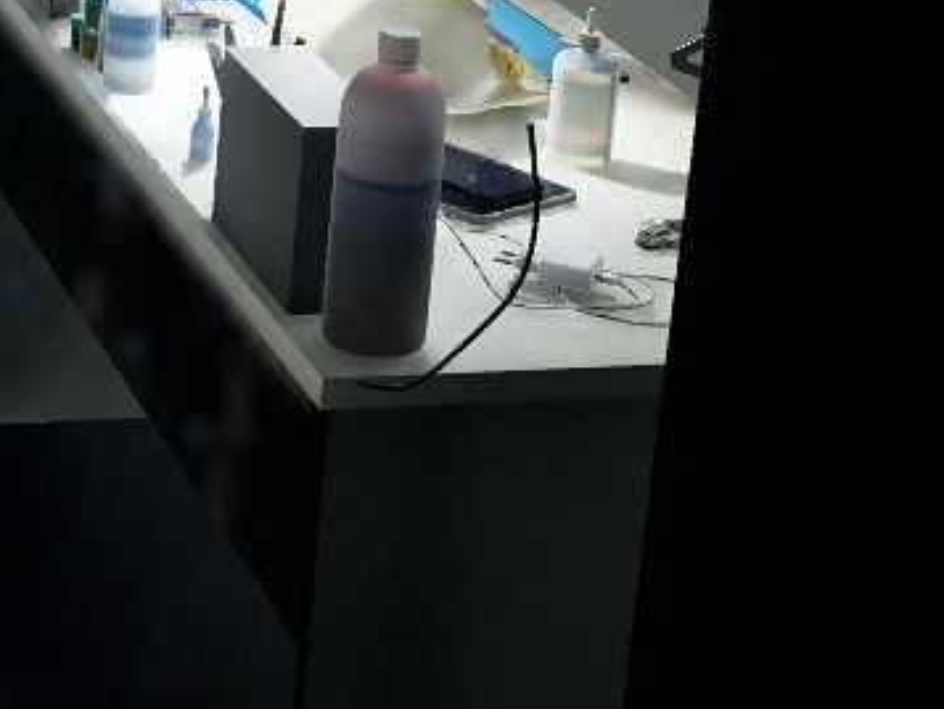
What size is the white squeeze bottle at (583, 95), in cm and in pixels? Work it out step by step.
Real size ≈ 10.4 cm
Edges: (577, 166), (588, 50)
Size in the image = √((588 - 577)² + (166 - 50)²) = 117 px
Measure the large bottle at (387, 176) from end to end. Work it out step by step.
Real size ≈ 21.9 cm
Edges: (371, 356), (398, 61)
Size in the image = √((398 - 371)² + (356 - 61)²) = 296 px
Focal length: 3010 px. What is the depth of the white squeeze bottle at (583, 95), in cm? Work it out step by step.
Depth = focal length × real size / size in the image = 3010 × 10.4 / 117 = 267.6 cm
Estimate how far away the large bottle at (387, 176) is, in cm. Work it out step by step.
Depth = focal length × real size / size in the image = 3010 × 21.9 / 296 = 222.7 cm
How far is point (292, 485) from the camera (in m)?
2.52
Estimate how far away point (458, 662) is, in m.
2.30
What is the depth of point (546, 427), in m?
2.26
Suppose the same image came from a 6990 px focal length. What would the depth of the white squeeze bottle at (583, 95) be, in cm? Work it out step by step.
Depth = focal length × real size / size in the image = 6990 × 10.4 / 117 = 621.3 cm
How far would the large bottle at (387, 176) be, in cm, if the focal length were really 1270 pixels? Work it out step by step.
Depth = focal length × real size / size in the image = 1270 × 21.9 / 296 = 94.0 cm
